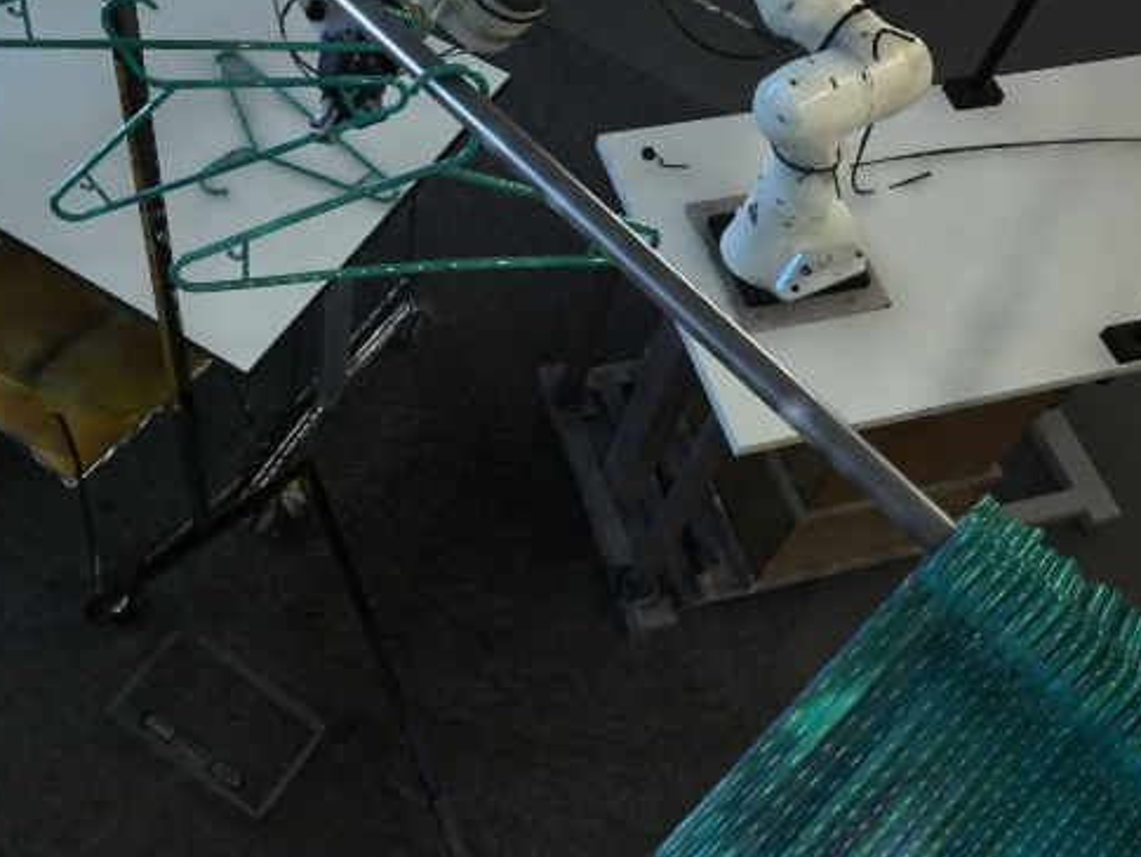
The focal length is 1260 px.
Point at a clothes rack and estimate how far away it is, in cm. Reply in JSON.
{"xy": [603, 222], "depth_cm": 83.6}
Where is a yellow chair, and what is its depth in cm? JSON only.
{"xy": [43, 377], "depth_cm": 213.9}
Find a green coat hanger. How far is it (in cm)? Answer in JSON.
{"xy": [330, 81], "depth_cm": 126.9}
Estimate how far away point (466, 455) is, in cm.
260.7
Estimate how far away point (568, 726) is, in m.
2.328
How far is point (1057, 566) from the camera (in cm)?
94.5
